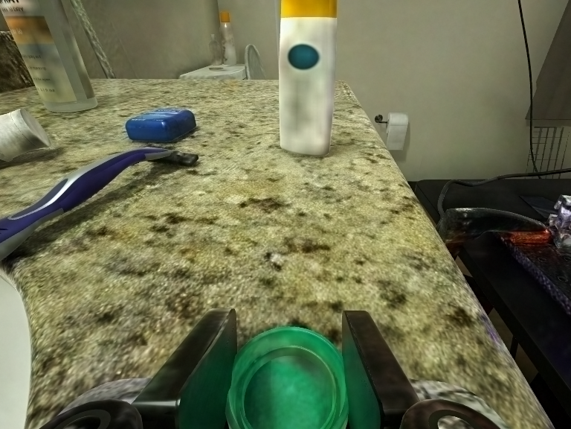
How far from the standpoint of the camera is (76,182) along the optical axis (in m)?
0.151

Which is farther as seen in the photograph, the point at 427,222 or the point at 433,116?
the point at 433,116

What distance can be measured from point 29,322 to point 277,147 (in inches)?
7.20

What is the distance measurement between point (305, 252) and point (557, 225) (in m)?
0.303

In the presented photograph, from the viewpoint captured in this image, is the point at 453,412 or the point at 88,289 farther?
the point at 88,289

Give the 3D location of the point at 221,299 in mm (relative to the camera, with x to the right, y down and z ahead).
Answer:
(-22, 30, 106)

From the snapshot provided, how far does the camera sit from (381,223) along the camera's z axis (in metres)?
0.143

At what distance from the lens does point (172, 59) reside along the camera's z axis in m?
1.050

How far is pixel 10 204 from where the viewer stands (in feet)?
0.562

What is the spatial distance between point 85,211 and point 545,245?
39.0cm

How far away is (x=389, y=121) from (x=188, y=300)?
167.3 centimetres

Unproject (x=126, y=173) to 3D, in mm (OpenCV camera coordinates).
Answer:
(-105, -27, 203)

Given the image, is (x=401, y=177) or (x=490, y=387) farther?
(x=401, y=177)

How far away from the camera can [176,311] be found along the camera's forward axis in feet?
0.336

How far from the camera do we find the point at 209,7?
1.375 meters

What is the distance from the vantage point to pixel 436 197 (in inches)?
15.63

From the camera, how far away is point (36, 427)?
75 millimetres
